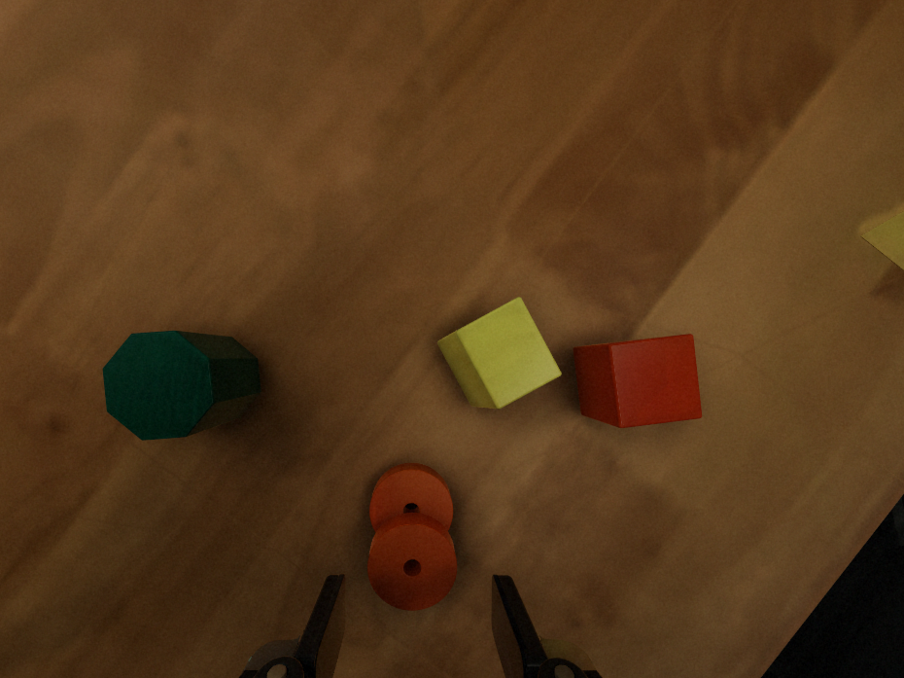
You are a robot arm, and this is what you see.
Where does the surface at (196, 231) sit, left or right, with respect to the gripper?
Left.
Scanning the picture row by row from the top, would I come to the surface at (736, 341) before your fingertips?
Yes.
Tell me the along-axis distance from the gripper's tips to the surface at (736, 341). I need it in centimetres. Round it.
3 cm.
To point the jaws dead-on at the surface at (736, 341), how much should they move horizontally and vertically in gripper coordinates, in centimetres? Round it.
Right: 15 cm, then up: 10 cm.
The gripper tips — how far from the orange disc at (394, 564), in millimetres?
14 mm.
